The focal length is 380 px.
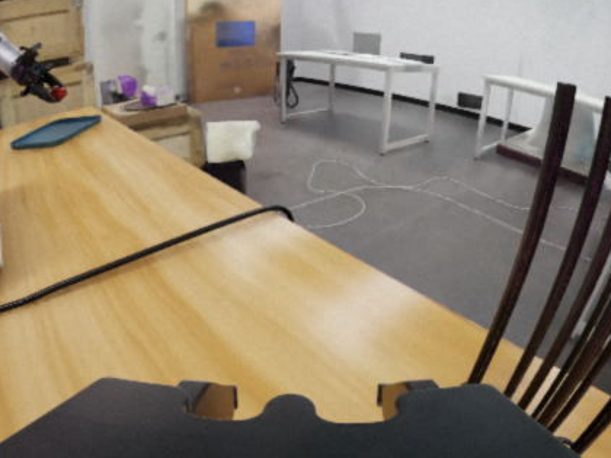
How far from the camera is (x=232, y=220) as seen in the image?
0.39 meters

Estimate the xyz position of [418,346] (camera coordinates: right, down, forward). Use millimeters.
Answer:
(82, 86, 262)

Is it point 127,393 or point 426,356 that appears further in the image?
point 426,356

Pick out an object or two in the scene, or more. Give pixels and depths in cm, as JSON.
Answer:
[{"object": "power cord", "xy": [213, 227], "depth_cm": 37.8}, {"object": "blue tray", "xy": [73, 128], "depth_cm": 81.4}]

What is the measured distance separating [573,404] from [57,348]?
0.31 metres

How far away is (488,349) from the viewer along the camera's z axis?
130 millimetres

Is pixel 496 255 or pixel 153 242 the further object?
pixel 496 255

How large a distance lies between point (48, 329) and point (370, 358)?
0.25 m

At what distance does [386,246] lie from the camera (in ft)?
5.87

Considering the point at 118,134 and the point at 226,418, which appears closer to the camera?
the point at 226,418

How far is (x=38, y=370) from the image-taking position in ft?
0.71

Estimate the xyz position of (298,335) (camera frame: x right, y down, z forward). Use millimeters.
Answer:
(-5, 78, 273)

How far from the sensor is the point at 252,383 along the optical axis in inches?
9.15

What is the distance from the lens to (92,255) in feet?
1.15

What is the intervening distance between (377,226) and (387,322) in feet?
5.61

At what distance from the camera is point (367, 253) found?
5.684 ft

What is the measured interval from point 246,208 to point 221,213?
0.100 feet

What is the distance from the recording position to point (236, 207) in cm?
45.3
